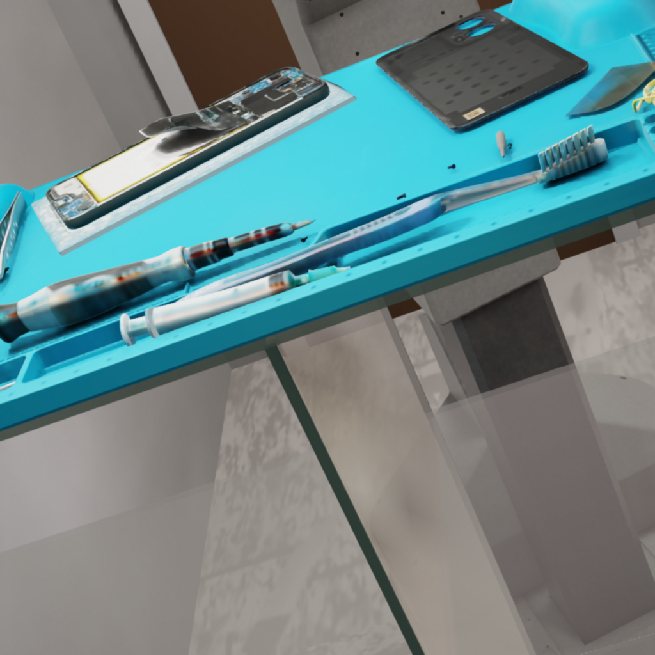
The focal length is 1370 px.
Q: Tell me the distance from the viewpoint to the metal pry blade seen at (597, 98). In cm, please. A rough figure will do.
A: 64 cm
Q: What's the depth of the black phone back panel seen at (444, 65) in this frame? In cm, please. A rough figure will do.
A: 76 cm
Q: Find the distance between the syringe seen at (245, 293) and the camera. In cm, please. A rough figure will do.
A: 58 cm
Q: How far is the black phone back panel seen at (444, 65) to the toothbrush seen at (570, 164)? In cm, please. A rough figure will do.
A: 20 cm
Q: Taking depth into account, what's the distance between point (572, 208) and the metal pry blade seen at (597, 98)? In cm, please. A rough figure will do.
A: 11 cm
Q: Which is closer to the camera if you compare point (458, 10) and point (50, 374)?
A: point (50, 374)
